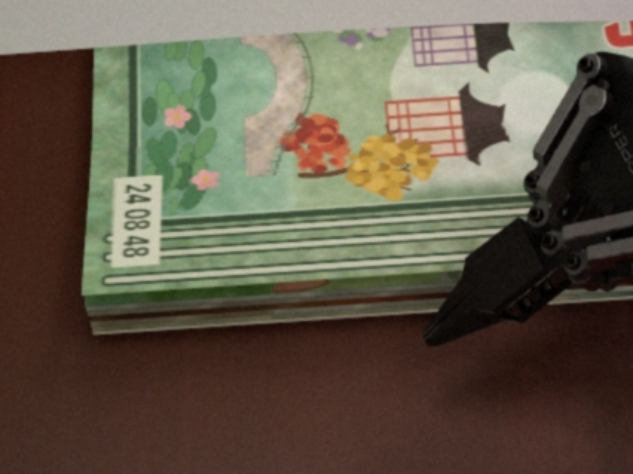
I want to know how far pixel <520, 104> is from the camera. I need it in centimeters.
79.5
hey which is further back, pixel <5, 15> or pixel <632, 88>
pixel <5, 15>
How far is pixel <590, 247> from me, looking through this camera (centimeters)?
65.3
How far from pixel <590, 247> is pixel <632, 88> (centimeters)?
6.0
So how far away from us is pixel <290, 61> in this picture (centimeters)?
81.3
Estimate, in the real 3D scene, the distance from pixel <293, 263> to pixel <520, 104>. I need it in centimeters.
12.6
